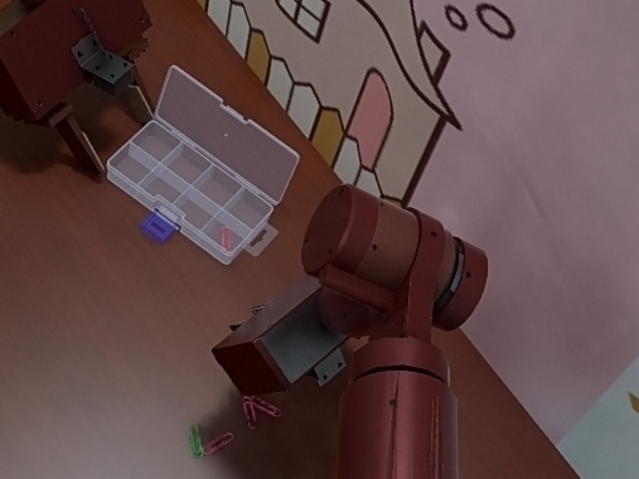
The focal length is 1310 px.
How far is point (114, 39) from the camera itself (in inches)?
43.72

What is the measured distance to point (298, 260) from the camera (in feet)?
3.77

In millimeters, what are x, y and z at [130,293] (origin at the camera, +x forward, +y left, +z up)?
(1102, 156, -44)

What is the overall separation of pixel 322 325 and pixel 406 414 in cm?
24.1

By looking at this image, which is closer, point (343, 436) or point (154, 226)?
point (343, 436)

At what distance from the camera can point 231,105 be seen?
1.22 meters

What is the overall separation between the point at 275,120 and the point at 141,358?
0.893 ft

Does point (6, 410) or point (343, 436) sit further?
point (6, 410)

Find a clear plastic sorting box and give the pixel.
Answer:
(218, 131)

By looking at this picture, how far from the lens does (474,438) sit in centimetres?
109.6

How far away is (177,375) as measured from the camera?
1.07 metres

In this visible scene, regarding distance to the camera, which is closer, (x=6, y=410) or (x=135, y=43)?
(x=6, y=410)

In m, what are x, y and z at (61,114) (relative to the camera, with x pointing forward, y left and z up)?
(1.086, 0.209, 0.102)

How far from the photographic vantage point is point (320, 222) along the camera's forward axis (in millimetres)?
790

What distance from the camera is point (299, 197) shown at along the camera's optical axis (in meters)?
1.18

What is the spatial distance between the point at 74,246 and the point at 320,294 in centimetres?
27.5

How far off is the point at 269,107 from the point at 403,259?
0.49 meters

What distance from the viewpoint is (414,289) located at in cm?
76.2
